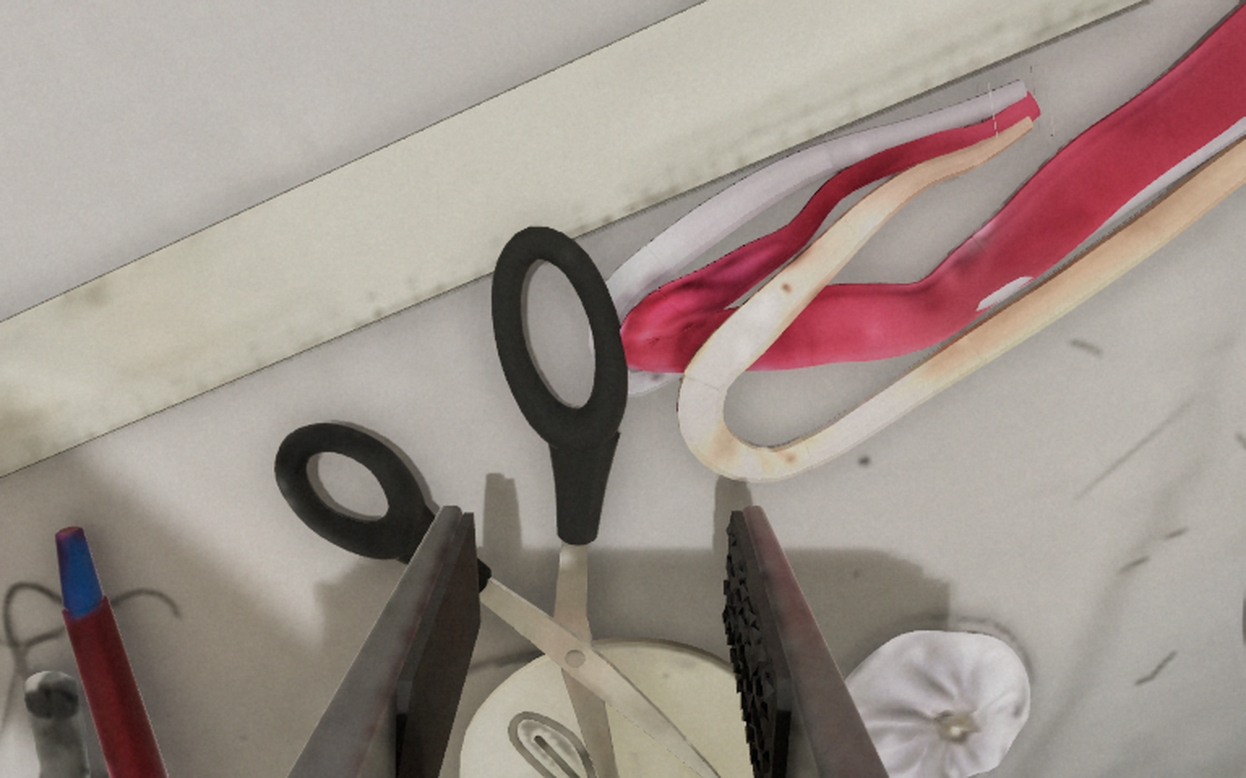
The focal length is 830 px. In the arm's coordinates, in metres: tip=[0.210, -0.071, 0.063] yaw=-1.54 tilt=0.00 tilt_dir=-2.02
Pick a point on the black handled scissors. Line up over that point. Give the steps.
Black handled scissors: at (570, 444)
Spot straight below the gripper: (605, 487)
Offset right in the image ≈ -0.008 m
Offset up in the image ≈ 0.013 m
Image right, in the arm's axes = (cos(yaw), sin(yaw)) = (cos(-1.54), sin(-1.54)) = (0.031, -1.000)
Image up, in the arm's axes = (-sin(yaw), cos(yaw)) = (1.000, 0.031)
Move = offset right · image right + offset up · image up = -0.008 · (0.031, -1.000) + 0.013 · (1.000, 0.031) = (0.013, 0.008) m
Goal = tip + move = (0.210, -0.071) + (0.013, 0.008) = (0.223, -0.063) m
Length of the move = √(0.013² + 0.008²) = 0.015 m
Lined up before moving (within 0.02 m)? 0.015 < 0.02, so yes
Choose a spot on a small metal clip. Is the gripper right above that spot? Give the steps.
Small metal clip: at (541, 718)
Spot straight below the gripper: (605, 487)
Offset right in the image ≈ -0.017 m
Offset up in the image ≈ -0.069 m
Image right, in the arm's axes = (cos(yaw), sin(yaw)) = (cos(-1.54), sin(-1.54)) = (0.031, -1.000)
Image up, in the arm's axes = (-sin(yaw), cos(yaw)) = (1.000, 0.031)
Move = offset right · image right + offset up · image up = -0.017 · (0.031, -1.000) + (-0.069) · (1.000, 0.031) = (-0.070, 0.015) m
Goal = tip + move = (0.210, -0.071) + (-0.070, 0.015) = (0.140, -0.056) m
Length of the move = √((-0.070)² + 0.015²) = 0.072 m
Lined up (within 0.02 m)? 0.072 ≥ 0.02, so no
